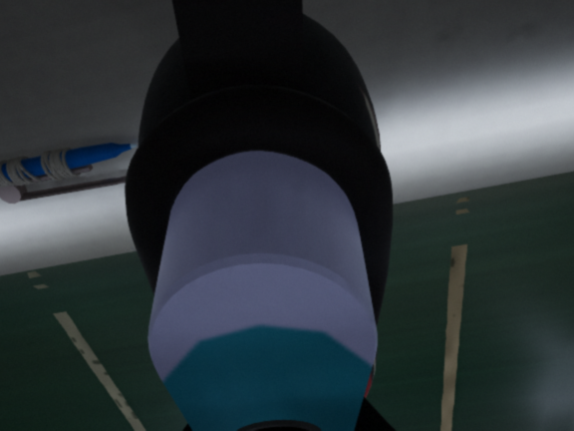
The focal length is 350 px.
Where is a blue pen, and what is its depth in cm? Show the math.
Location: (45, 168)
Edges: (9, 159), (17, 202)
Size in the image = √((17 − 9)² + (202 − 159)²) = 44 px
Real size ≈ 2.5 cm
Depth = focal length × real size / size in the image = 350 × 2.5 / 44 = 19.9 cm
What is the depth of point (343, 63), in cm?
6.9
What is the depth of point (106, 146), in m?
0.180
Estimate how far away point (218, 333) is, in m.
0.033
